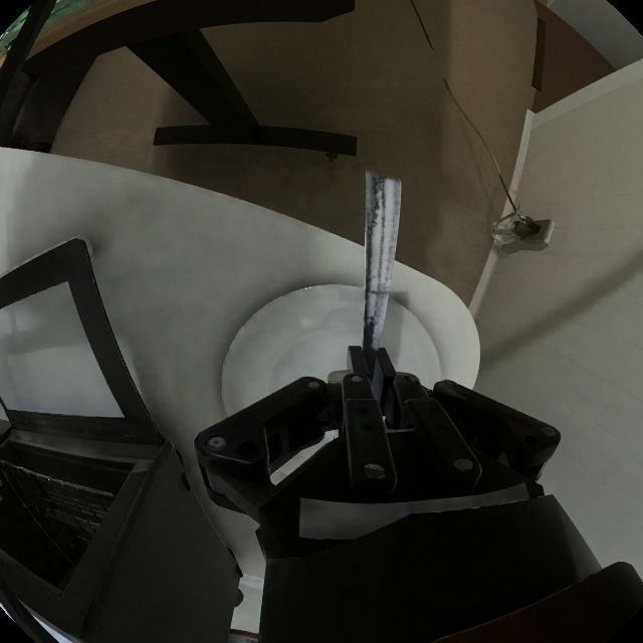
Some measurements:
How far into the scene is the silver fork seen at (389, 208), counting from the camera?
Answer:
13.5 cm
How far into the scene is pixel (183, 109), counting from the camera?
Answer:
80.0 cm
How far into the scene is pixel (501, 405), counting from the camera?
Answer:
10.0 cm
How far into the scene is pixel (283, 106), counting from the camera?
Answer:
81.3 cm
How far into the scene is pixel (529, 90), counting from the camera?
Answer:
75.6 cm
